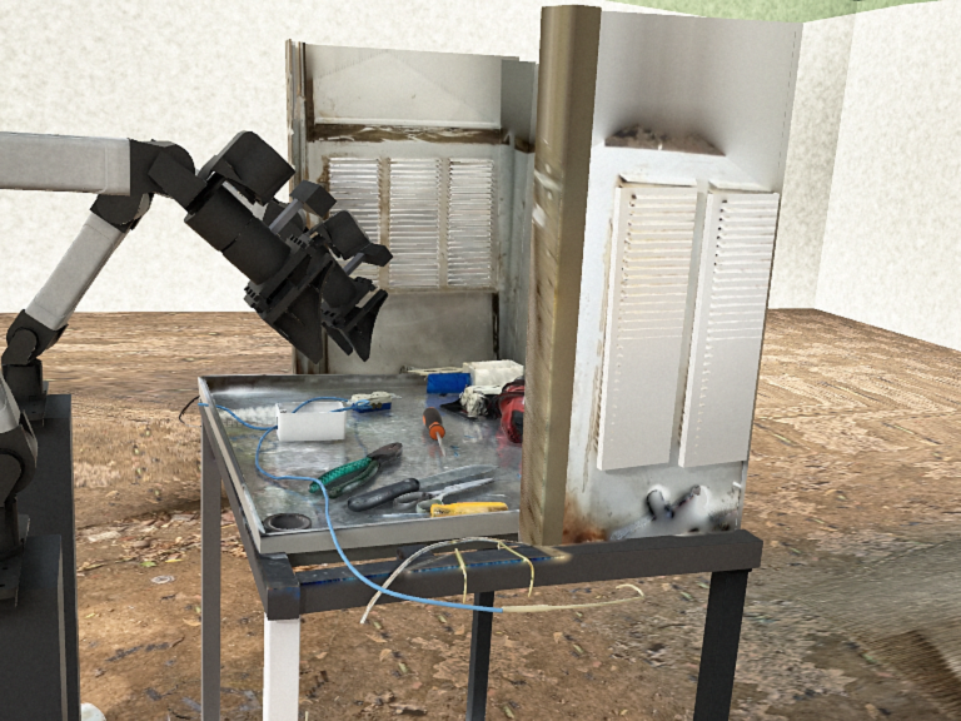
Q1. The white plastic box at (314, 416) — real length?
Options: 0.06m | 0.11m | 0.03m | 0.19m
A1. 0.11m

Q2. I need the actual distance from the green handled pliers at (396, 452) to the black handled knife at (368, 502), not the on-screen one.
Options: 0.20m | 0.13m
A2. 0.20m

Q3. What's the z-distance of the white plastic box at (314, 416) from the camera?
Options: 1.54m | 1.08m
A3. 1.54m

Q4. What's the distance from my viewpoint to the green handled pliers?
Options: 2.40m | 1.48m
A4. 1.48m

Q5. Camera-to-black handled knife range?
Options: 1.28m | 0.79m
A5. 1.28m

